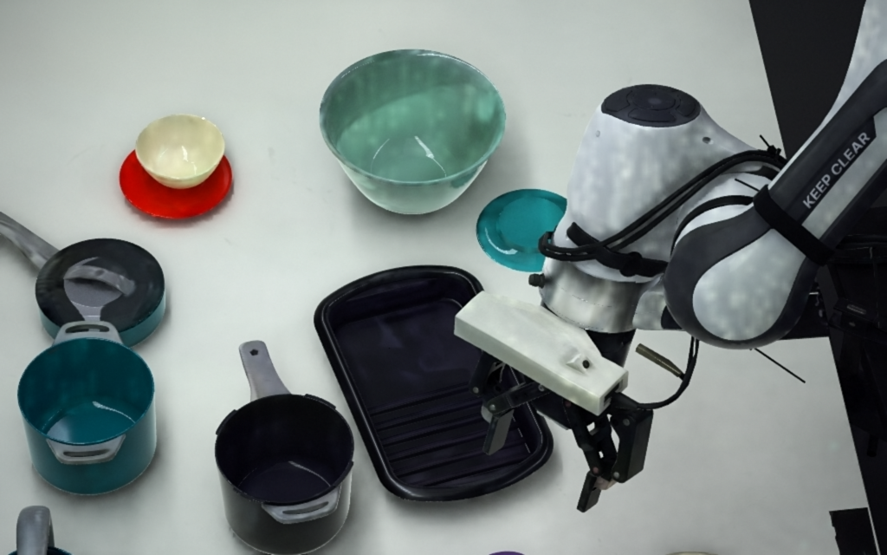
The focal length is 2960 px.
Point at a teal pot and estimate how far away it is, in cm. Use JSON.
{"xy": [110, 429], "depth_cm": 253.3}
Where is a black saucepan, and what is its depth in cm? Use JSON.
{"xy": [259, 442], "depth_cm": 248.9}
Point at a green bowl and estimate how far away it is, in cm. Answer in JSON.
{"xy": [402, 114], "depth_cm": 274.3}
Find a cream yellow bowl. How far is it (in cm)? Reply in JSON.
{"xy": [197, 146], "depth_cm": 273.4}
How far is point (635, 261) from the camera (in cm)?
216.4
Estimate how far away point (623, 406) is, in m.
2.144
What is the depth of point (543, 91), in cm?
280.9
